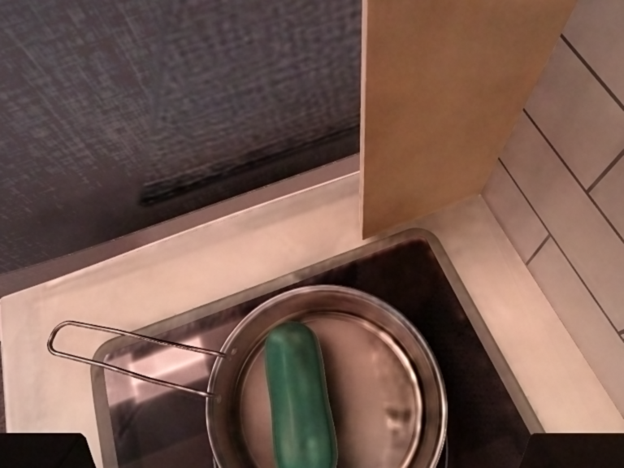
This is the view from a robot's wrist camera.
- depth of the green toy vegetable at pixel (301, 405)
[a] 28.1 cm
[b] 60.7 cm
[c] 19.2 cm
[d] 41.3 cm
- c
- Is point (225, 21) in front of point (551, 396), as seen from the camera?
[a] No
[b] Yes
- a
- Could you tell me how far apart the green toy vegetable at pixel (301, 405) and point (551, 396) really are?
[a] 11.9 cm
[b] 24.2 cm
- a
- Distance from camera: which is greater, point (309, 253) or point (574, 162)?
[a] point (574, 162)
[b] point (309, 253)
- b
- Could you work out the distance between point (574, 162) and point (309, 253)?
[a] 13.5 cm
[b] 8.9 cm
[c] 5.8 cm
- a
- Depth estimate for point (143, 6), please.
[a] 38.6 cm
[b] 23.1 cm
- b
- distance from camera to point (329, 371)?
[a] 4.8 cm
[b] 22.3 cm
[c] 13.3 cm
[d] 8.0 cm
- b
